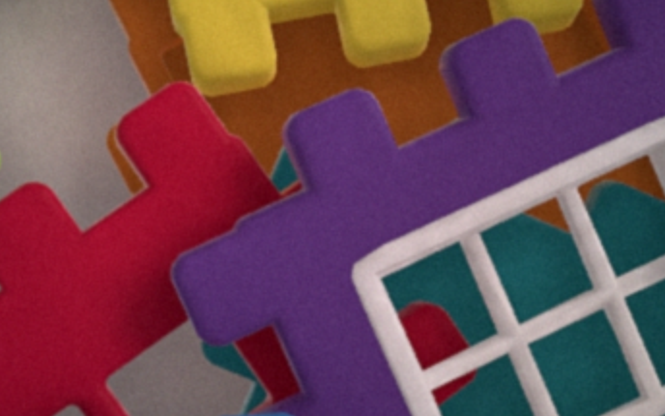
(1) What's the z-distance of the spot at pixel 611,144 from the camera, in centimeters? No need to be exact.
Solution: Somewhere near 12 cm.
(2) If I'm looking through this camera, how far away is the spot at pixel 279,300, in centimeters? No need to be exact.
Solution: Estimated at 11 cm.
(3) What is the distance between the spot at pixel 279,300 and the spot at pixel 495,318, measured point to point, in centimeters? No need to be exact.
Solution: Straight line: 2 cm.
(4) What's the depth of the spot at pixel 495,318 in this frame, in centimeters? No need to be exact.
Solution: Its depth is about 12 cm.
(5) distance from camera to the spot at pixel 213,173, in centimeters? No need to be exact.
Solution: The spot at pixel 213,173 sits about 12 cm away.
